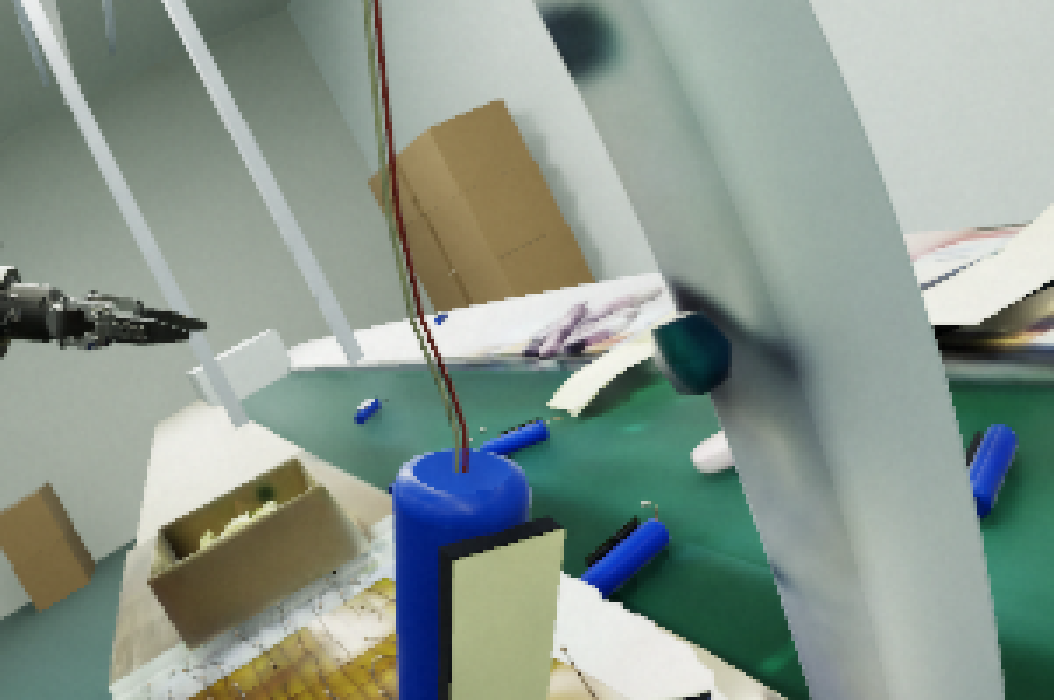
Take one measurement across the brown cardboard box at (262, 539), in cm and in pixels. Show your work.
Real span ≈ 15.8 cm
Edge pixels: (157, 599), (335, 498)
Apparent span = √((335 − 157)² + (599 − 498)²) = 205 px
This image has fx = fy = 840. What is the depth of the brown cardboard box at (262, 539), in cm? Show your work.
Distance = focal length × real span ÷ apparent span = 840 × 15.8 ÷ 205 = 64.7 cm
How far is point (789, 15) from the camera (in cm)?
13.3
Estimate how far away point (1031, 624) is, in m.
0.27
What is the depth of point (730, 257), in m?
0.14
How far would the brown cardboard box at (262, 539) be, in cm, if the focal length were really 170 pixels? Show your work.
Distance = focal length × real span ÷ apparent span = 170 × 15.8 ÷ 205 = 13.1 cm
